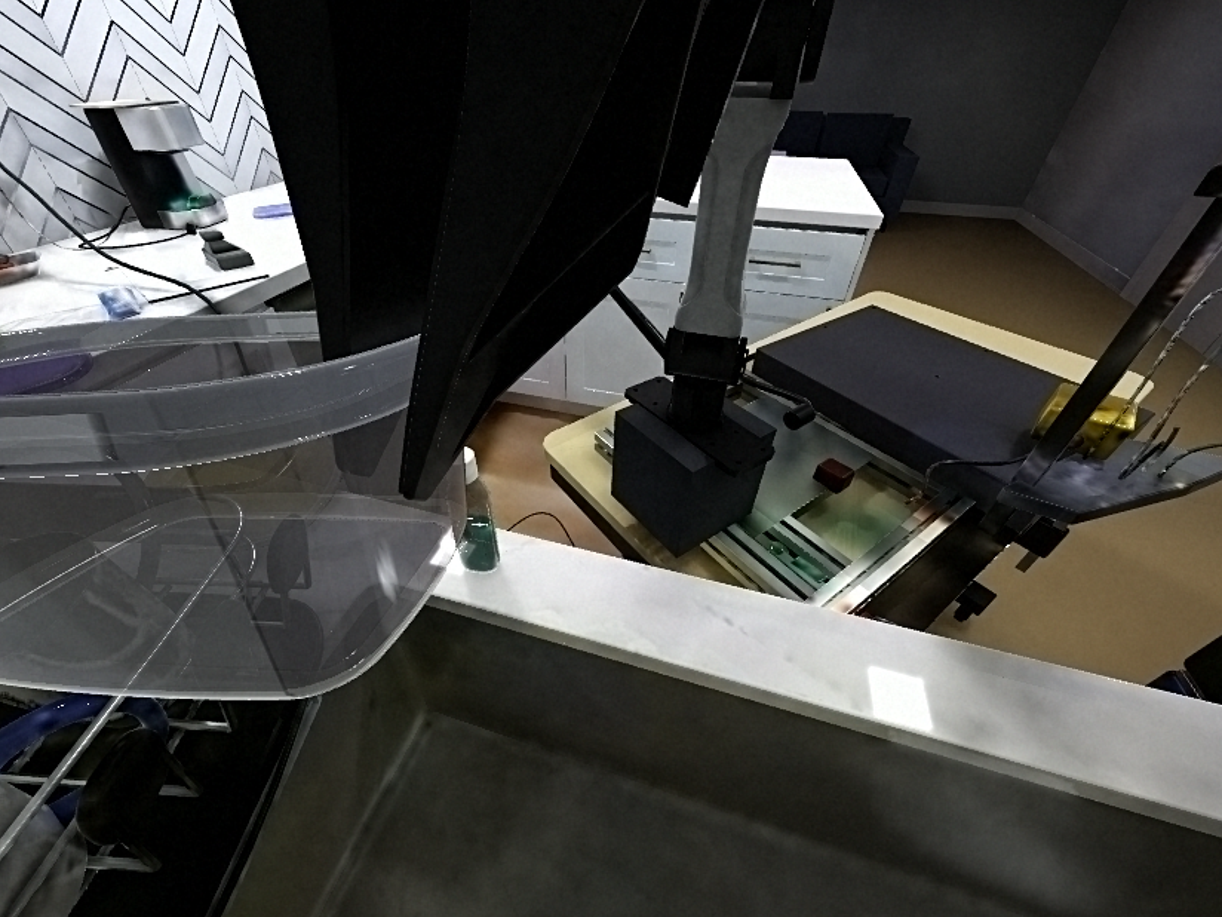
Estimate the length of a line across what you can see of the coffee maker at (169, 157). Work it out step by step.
True size ≈ 22.0 cm
Edge pixels: (118, 182), (203, 141)
Size in pixels = √((203 − 118)² + (182 − 141)²) = 94 px
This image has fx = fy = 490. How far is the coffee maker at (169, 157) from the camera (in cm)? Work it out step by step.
Distance from the camera = focal length × true size / size in pixels = 490 × 22.0 / 94 = 114.7 cm
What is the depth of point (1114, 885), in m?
0.364
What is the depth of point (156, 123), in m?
1.103
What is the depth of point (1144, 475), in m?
0.617
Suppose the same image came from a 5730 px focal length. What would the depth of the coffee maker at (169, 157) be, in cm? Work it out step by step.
Distance from the camera = focal length × true size / size in pixels = 5730 × 22.0 / 94 = 1341.1 cm
